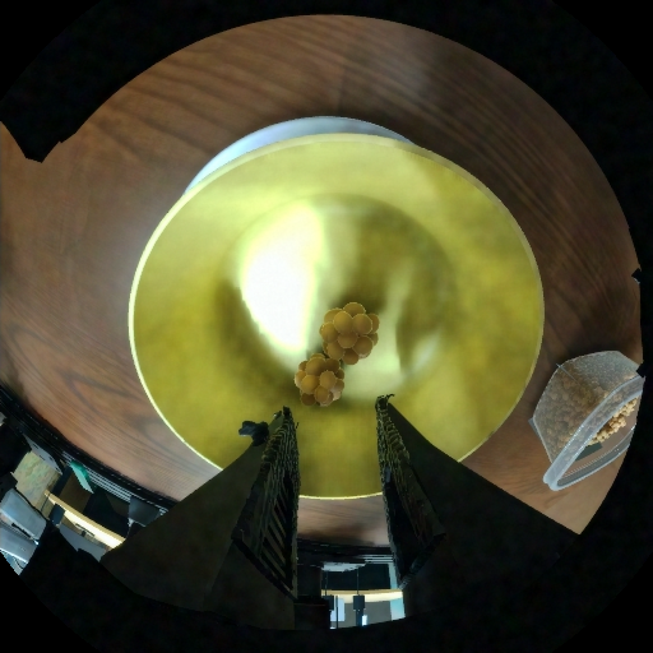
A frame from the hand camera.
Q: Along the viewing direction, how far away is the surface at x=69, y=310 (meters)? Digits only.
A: 0.149
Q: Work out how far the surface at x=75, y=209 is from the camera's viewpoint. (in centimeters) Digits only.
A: 11.4
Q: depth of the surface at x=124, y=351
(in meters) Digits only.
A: 0.166
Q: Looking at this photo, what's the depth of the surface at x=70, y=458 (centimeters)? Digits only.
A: 24.0
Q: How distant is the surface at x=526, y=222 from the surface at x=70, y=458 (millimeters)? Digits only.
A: 567
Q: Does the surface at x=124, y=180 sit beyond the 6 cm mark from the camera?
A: Yes
